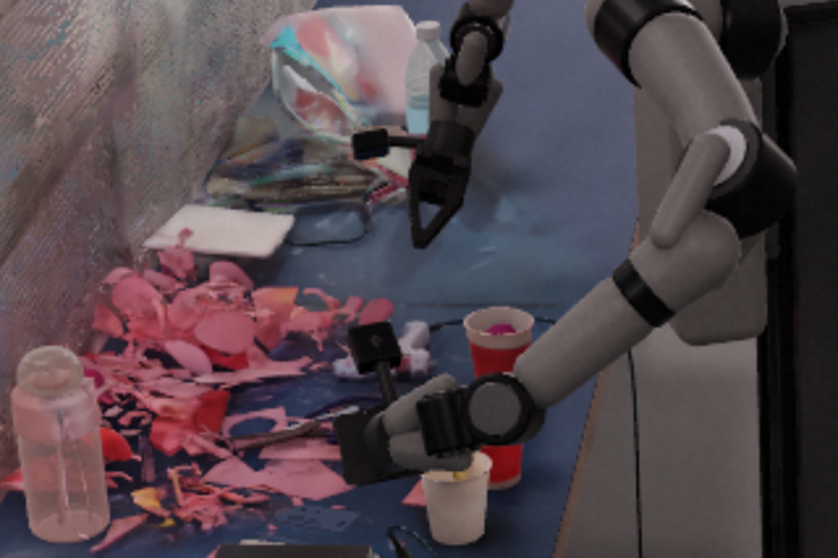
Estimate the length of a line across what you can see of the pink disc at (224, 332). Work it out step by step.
Physical size ≈ 7.1 cm
Edges: (193, 332), (255, 332)
Size in pixels = 255 - 193 = 62 px
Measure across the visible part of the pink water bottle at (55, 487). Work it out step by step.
Physical size ≈ 8.3 cm
Edges: (23, 491), (104, 482)
Size in pixels = √((104 - 23)² + (491 - 482)²) = 81 px
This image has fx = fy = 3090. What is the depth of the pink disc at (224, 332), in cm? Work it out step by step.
Depth = focal length × physical size / size in pixels = 3090 × 7.1 / 62 = 353.9 cm
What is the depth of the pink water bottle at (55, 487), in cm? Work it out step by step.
Depth = focal length × physical size / size in pixels = 3090 × 8.3 / 81 = 316.6 cm
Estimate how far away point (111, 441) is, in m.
3.264
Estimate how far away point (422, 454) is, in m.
2.746
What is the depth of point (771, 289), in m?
3.171
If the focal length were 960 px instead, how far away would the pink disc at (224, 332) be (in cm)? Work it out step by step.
Depth = focal length × physical size / size in pixels = 960 × 7.1 / 62 = 109.9 cm
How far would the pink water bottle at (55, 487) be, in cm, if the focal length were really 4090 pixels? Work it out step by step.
Depth = focal length × physical size / size in pixels = 4090 × 8.3 / 81 = 419.1 cm
